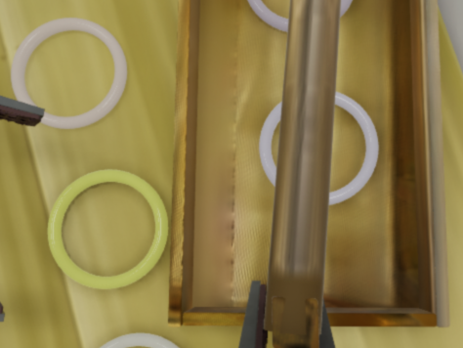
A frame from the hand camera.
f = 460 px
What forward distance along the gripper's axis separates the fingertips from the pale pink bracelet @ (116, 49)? 14.5 cm
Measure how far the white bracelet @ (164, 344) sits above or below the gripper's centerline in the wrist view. Down by 6.7 cm
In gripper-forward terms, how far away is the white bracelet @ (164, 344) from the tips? 6.2 cm
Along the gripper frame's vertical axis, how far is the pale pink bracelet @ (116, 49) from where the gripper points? Up by 9.3 cm
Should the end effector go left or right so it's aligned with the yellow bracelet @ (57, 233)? Left
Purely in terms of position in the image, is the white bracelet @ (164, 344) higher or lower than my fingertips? Lower
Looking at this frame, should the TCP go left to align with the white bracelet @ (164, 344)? Yes
